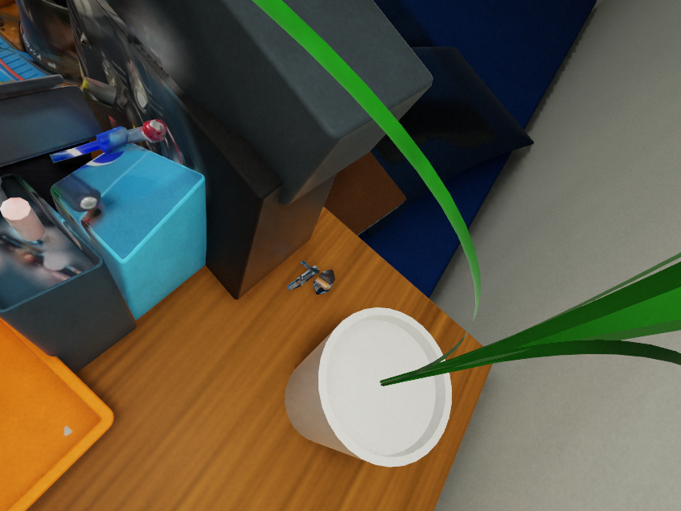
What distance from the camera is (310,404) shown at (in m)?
0.27

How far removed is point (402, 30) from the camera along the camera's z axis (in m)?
1.03

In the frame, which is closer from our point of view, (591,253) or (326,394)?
(326,394)

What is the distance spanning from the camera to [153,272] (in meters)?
0.27

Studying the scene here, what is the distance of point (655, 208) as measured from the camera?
440 millimetres

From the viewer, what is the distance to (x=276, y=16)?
8.6cm

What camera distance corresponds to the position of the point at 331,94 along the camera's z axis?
7.50 inches

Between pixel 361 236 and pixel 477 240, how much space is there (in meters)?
0.26

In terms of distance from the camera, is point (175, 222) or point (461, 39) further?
point (461, 39)

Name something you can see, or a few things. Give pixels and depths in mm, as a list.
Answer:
- light blue box [155,202]: 240 mm
- dark grey box [45,301]: 213 mm

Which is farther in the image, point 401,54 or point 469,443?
point 469,443

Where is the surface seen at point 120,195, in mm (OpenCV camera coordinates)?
(-124, -34, 240)

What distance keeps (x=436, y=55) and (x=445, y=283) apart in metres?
0.50

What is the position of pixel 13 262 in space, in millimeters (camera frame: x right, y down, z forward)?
(-174, 4, 229)

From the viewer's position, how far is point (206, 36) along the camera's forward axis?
0.667 ft

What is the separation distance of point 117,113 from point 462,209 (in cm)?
71.2

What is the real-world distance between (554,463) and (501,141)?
0.73 m

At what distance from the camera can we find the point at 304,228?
0.35 m
